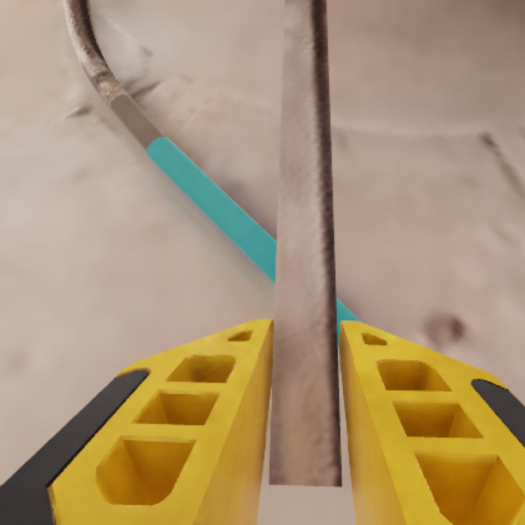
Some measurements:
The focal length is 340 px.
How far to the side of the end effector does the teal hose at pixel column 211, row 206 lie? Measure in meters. Roughly 0.047 m to the left.
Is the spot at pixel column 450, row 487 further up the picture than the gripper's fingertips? No.
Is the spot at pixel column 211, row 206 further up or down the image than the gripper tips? In the image, the spot at pixel column 211, row 206 appears further up.
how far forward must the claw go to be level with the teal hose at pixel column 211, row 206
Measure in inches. 3.2 in along the approach axis.
